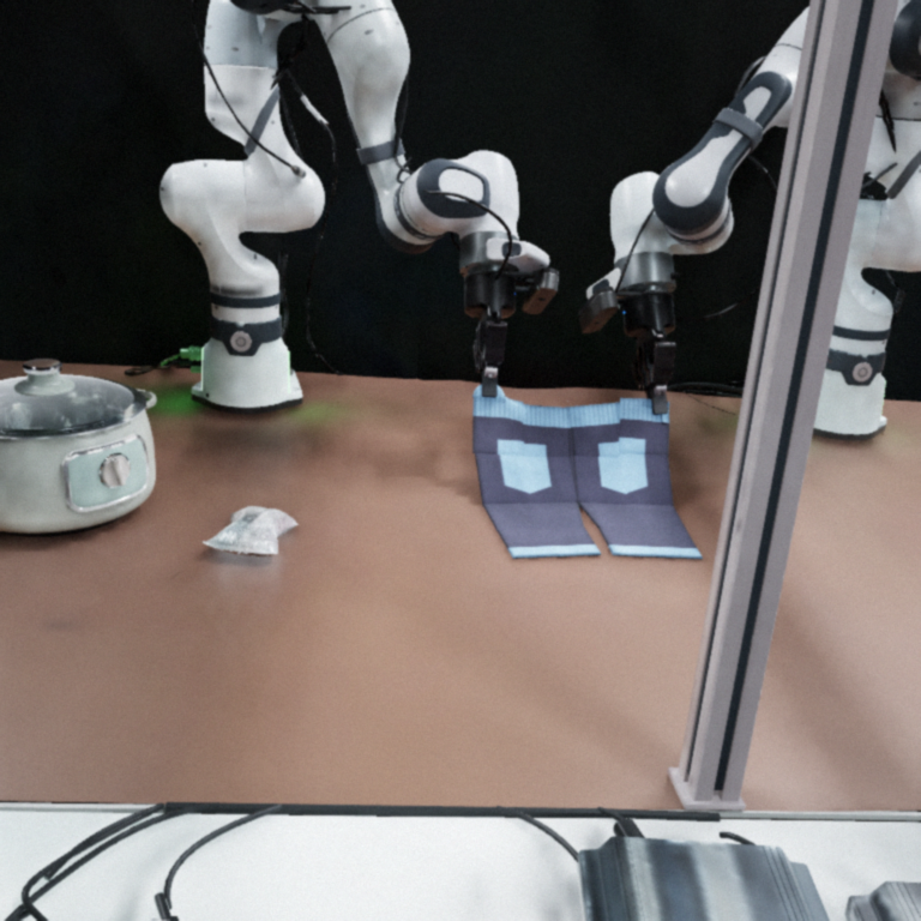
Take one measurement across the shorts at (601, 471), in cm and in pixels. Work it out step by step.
Real size ≈ 28.2 cm
Opposite edges: (477, 471), (670, 471)
Apparent size = 670 − 477 = 193 px
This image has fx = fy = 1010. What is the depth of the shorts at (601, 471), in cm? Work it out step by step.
Distance from the camera = focal length × real size ÷ apparent size = 1010 × 28.2 ÷ 193 = 147.6 cm
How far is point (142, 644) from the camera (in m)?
1.030
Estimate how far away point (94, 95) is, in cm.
175.8
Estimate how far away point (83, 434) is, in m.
1.198
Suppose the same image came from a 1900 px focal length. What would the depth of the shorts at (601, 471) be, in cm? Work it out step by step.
Distance from the camera = focal length × real size ÷ apparent size = 1900 × 28.2 ÷ 193 = 277.6 cm
